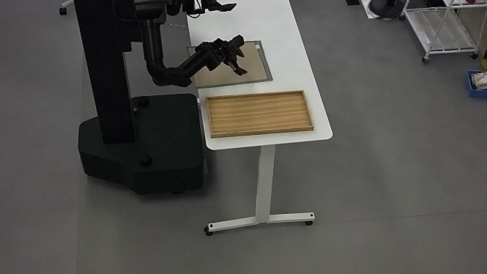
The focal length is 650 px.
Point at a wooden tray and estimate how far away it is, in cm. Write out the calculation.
Location: (220, 113)
Endpoints: (210, 116), (305, 109)
Size in pixels = √((305 - 210)² + (116 - 109)²) = 95 px
Real size ≈ 46.9 cm
Depth = focal length · real size / size in pixels = 650 · 46.9 / 95 = 320.9 cm
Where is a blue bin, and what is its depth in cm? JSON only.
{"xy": [475, 86], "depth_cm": 450.0}
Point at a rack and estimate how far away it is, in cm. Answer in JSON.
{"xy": [437, 33], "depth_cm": 452.0}
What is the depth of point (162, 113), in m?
3.788
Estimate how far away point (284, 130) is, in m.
3.053
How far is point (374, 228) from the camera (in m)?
3.697
